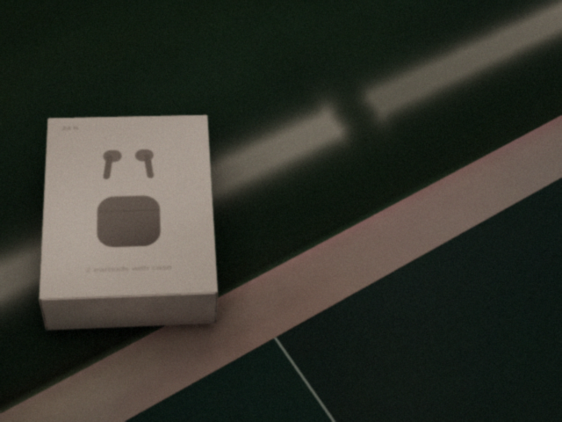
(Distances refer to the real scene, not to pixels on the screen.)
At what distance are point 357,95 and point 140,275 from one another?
0.221 meters

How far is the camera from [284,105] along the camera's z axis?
2.355 ft

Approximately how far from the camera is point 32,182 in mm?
668

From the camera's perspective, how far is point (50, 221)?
60.8cm

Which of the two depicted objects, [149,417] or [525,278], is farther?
[525,278]

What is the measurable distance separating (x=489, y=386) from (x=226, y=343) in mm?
153

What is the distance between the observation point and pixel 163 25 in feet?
2.460

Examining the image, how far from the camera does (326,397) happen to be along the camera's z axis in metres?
0.599

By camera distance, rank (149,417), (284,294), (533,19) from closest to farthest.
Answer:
(149,417) → (284,294) → (533,19)

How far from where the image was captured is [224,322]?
62.1cm

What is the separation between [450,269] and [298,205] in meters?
0.103

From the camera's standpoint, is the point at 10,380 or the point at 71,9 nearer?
the point at 10,380

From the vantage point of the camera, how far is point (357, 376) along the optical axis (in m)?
0.608

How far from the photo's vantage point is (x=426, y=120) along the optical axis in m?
0.719

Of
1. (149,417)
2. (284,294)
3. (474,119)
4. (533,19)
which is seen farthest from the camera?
(533,19)

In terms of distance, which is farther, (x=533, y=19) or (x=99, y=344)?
(x=533, y=19)

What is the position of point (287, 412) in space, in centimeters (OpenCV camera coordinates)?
(0.4, 11.2, 59.3)

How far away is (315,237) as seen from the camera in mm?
661

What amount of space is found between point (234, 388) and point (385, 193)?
0.168 meters

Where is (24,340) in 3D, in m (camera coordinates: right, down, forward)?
(-0.147, 0.074, 0.607)

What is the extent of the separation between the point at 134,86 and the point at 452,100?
21.7cm

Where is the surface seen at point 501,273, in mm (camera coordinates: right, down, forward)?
(136, 39, 654)

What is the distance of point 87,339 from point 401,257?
0.644 feet
